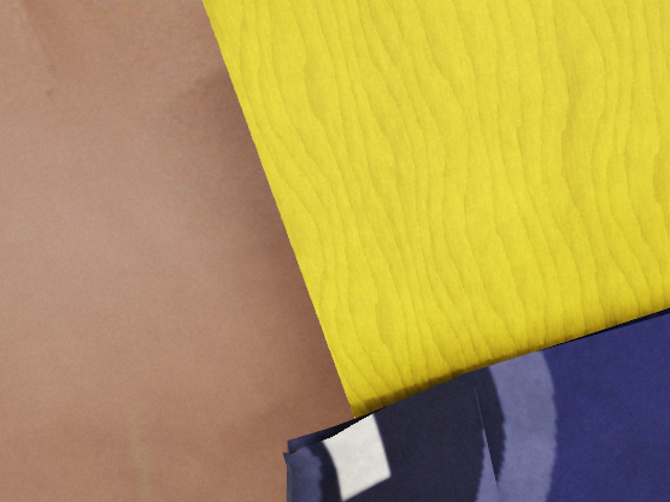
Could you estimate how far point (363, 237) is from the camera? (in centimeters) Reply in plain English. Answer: Relative to the camera, point (363, 237) sits at a depth of 10.0cm.
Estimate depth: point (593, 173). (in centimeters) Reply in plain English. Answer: Point (593, 173) has a depth from the camera of 9.3cm.
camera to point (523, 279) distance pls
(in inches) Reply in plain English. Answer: From where the picture was taken, point (523, 279) is about 3.8in away.
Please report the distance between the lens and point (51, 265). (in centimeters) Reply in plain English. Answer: Point (51, 265) is at a depth of 19.9cm.
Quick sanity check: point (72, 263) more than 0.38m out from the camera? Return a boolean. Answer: false
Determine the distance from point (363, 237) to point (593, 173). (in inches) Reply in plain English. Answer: Measured point to point, point (363, 237) and point (593, 173) are 2.4in apart.
